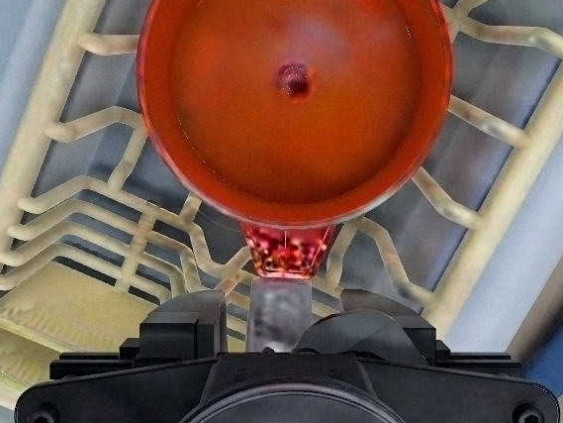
Operator: Which is nearer to the camera, would you say: the spot at (496, 398) or the spot at (9, 271)?
Robot: The spot at (496, 398)
Operator: Work out how far the spot at (470, 301) is from the camera's viewpoint.
Robot: ~0.211 m
Operator: Depth to the spot at (29, 370), please.
Robot: ~0.215 m
